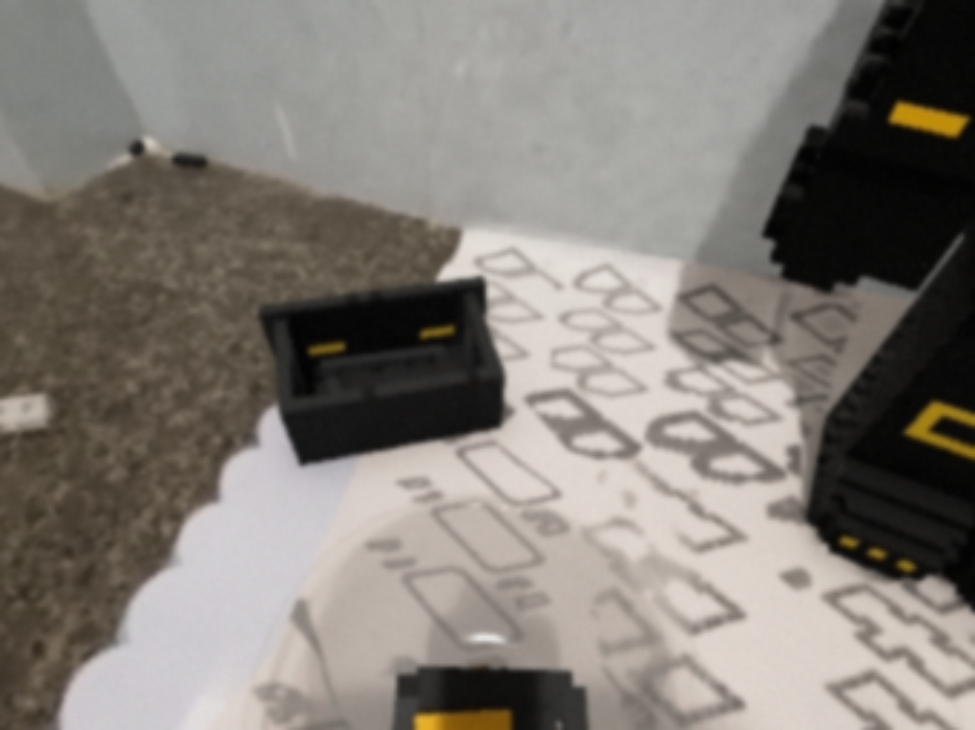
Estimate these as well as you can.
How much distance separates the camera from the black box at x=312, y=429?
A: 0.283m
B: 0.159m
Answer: A
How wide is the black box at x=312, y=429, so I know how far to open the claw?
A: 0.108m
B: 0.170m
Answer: A
